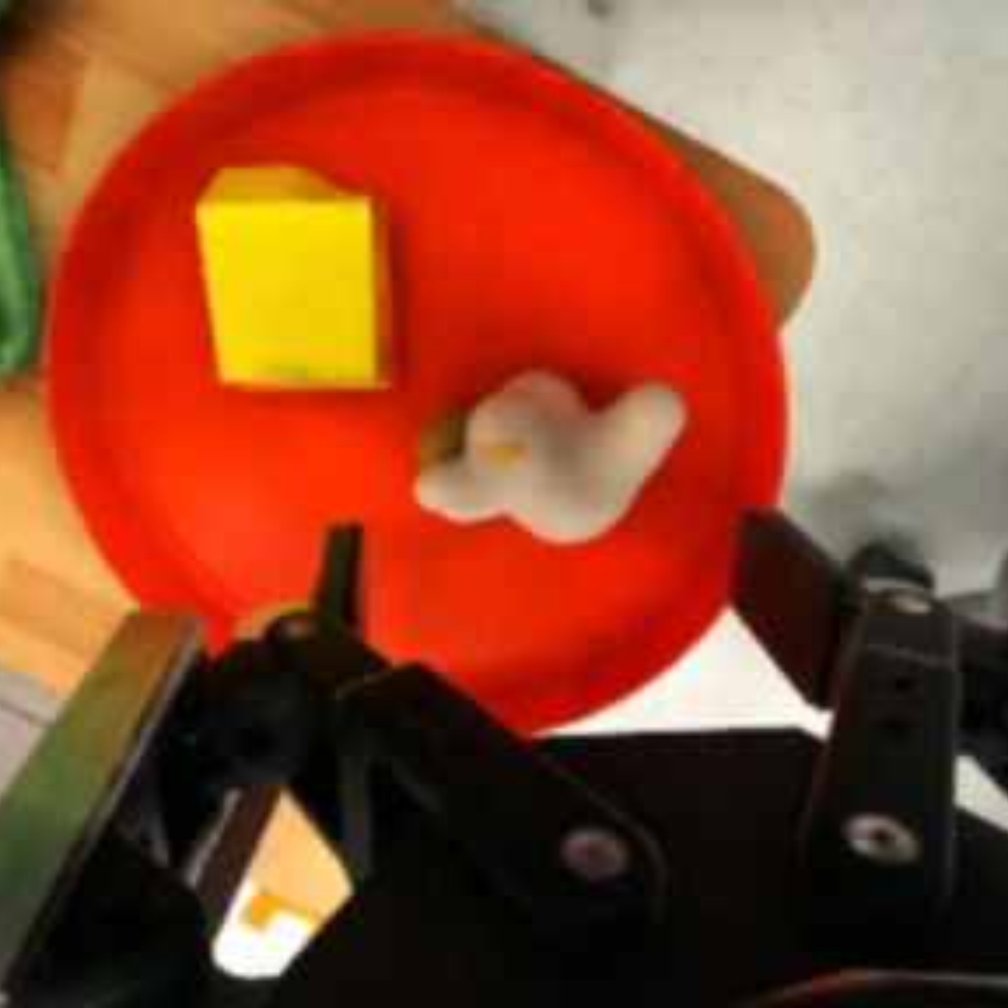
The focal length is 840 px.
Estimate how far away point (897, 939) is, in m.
0.071
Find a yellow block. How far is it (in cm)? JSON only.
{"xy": [274, 285], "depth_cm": 19.1}
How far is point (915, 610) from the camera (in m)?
0.118
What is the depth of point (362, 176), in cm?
19.5
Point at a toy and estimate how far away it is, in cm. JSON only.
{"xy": [512, 453], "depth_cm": 18.1}
